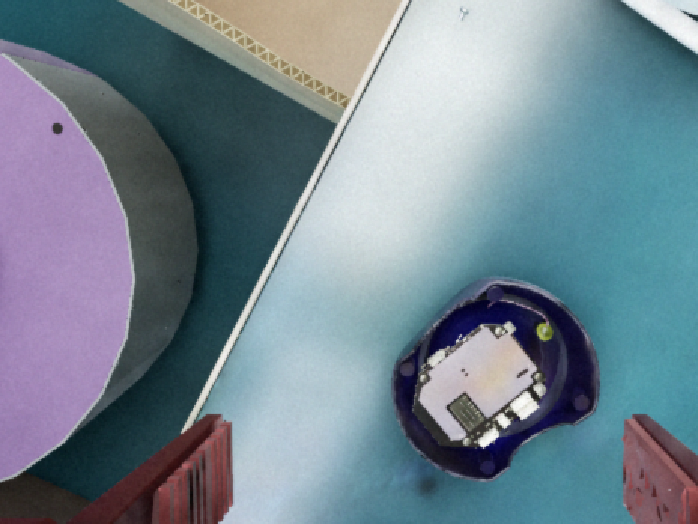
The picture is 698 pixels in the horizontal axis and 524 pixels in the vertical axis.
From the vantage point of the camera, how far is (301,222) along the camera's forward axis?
0.391m

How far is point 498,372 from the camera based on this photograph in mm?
360

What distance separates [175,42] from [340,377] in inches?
33.64

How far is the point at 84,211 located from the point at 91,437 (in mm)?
522

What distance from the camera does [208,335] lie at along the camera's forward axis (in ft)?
3.871

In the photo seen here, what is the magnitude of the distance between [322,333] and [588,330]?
0.486 feet

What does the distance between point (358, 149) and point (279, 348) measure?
117mm

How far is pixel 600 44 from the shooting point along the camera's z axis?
365 mm

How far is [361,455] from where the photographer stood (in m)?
0.408

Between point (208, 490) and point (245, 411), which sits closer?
point (208, 490)

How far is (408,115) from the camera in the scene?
0.378m

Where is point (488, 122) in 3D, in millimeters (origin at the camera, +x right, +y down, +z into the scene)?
(74, -74, 375)

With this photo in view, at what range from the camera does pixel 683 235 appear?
0.375 m

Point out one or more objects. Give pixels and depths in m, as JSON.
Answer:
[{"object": "dark rounded cover", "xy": [485, 396], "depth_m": 0.362}]

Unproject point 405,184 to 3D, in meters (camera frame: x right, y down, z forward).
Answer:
(0.031, -0.042, 0.384)

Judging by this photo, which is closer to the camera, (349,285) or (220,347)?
(349,285)

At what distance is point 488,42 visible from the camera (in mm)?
369

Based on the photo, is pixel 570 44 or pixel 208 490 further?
pixel 570 44
